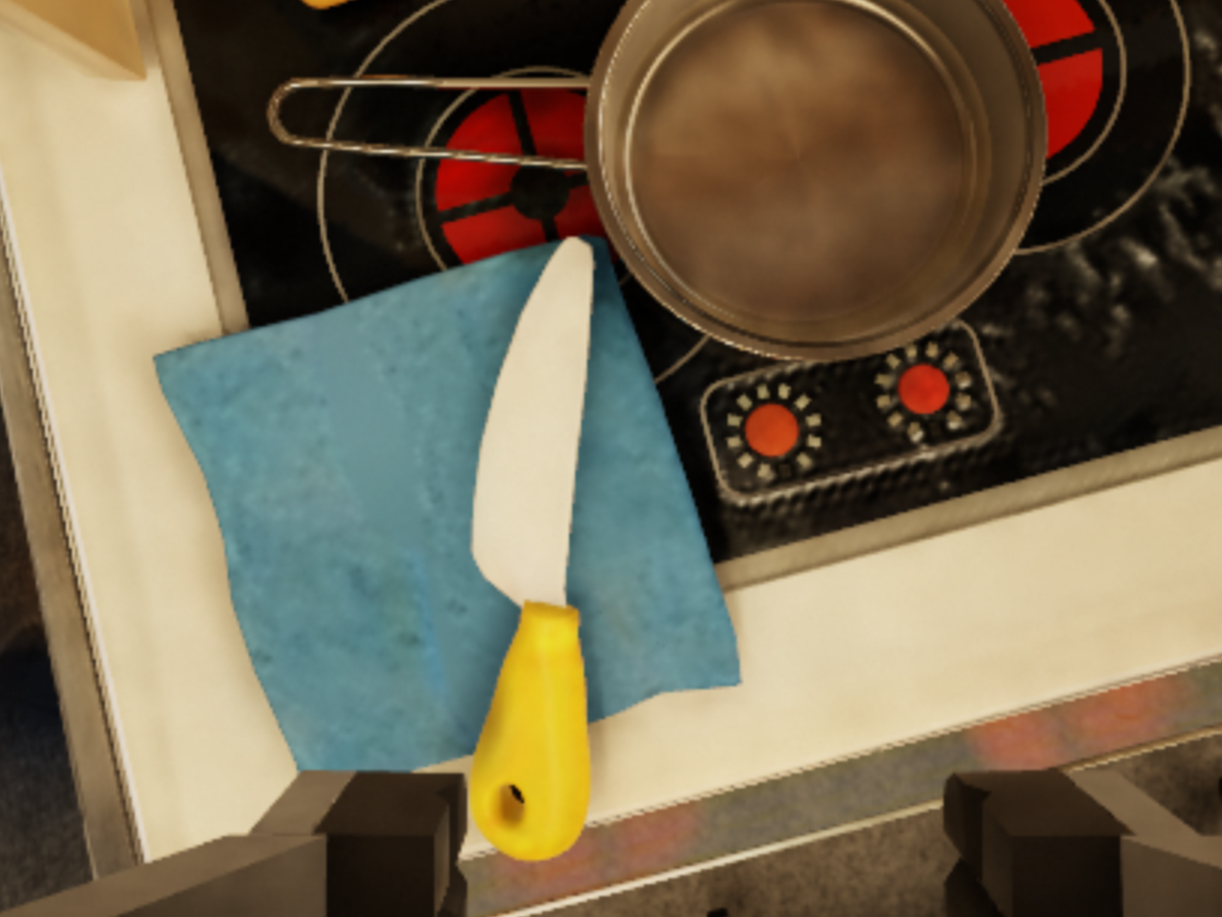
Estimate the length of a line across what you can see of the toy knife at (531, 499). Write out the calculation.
True size: about 12.4 cm
Edge pixels: (529, 859), (533, 293)
Size in the image = sqrt((533 - 529)^2 + (859 - 293)^2) = 566 px
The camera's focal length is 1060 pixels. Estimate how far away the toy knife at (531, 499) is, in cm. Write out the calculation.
Depth = focal length * true size / size in the image = 1060 * 12.4 / 566 = 23.2 cm
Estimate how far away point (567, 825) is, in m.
0.232
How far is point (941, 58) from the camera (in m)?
0.254
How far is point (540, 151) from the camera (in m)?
0.258
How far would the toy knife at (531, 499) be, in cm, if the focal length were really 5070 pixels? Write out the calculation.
Depth = focal length * true size / size in the image = 5070 * 12.4 / 566 = 111.1 cm
